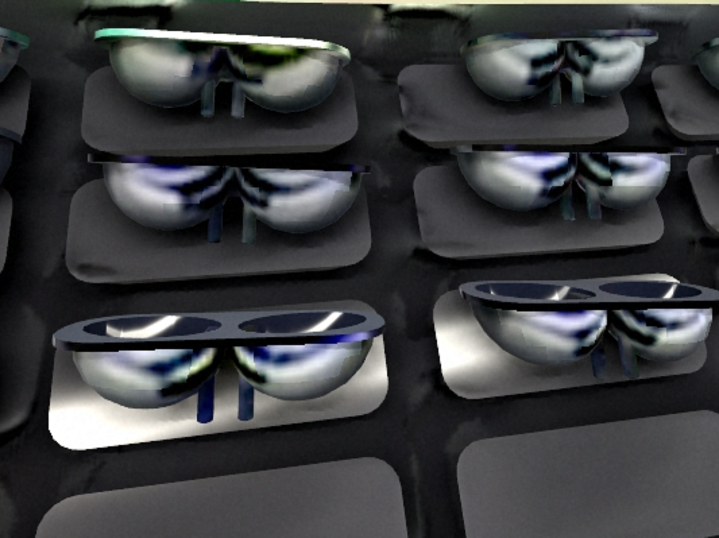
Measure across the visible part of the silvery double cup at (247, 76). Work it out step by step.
Physical size ≈ 4.7 cm
Edge pixels: (113, 68), (337, 82)
Size in pixels = √((337 - 113)² + (82 - 68)²) = 224 px
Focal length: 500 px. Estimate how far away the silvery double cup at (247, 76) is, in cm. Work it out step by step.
Depth = focal length × physical size / size in pixels = 500 × 4.7 / 224 = 10.5 cm
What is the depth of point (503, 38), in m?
0.12
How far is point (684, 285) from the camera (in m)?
0.11
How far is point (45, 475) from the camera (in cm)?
9.2
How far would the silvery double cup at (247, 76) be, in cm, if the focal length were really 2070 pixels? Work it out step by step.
Depth = focal length × physical size / size in pixels = 2070 × 4.7 / 224 = 43.4 cm
